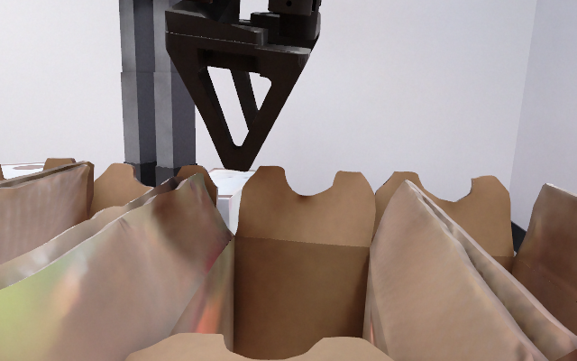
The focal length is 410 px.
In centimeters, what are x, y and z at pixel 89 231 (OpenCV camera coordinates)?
(-9.5, 2.4, 19.6)

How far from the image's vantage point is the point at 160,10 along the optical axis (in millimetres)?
808

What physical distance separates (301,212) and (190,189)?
0.287 feet

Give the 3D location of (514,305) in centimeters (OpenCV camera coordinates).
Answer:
(7.4, 4.1, 13.3)

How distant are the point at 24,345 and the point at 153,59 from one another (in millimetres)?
869

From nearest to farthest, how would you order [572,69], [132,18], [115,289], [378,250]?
[115,289]
[378,250]
[132,18]
[572,69]

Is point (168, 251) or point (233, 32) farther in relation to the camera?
point (168, 251)

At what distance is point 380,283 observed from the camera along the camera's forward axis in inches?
9.19

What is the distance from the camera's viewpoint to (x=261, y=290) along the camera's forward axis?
0.327 meters

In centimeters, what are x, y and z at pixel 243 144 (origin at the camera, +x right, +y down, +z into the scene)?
(-2.4, -2.0, 22.4)

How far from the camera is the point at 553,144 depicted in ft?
6.017

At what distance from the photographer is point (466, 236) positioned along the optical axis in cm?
18.2

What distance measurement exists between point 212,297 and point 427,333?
0.514 ft

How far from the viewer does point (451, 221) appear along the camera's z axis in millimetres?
204

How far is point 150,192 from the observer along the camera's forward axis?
25.8 centimetres

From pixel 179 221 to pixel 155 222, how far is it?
28 millimetres

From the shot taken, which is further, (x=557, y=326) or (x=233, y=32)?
(x=233, y=32)

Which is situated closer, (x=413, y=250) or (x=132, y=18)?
(x=413, y=250)

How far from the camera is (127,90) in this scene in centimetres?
87.9

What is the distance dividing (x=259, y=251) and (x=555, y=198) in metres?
0.211

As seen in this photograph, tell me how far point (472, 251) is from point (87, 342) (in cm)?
15.4

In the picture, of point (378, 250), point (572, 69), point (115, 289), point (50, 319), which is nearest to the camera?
point (50, 319)

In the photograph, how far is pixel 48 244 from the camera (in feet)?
0.565
